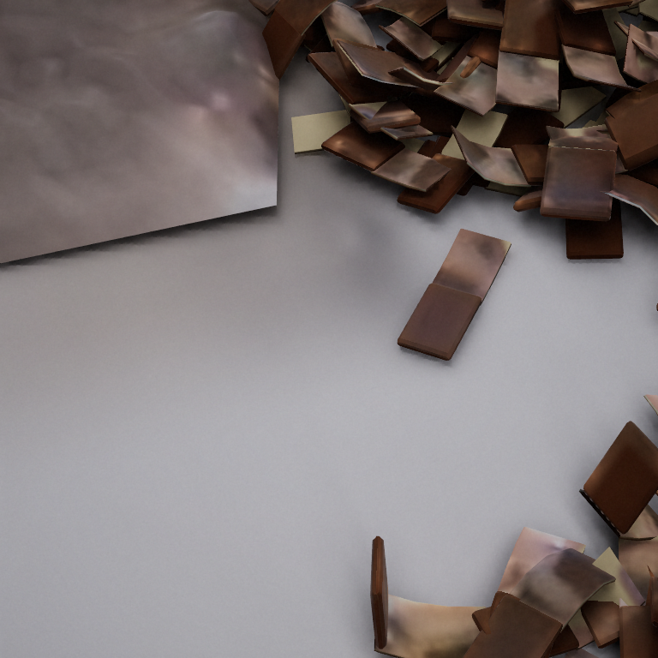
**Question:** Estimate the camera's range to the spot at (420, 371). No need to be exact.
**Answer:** 0.40m

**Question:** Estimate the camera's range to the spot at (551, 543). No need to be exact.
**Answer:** 0.36m

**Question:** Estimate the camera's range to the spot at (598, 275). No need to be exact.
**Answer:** 0.41m

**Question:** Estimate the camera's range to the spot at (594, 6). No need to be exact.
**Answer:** 0.42m

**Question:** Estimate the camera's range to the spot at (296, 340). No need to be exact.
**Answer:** 0.41m

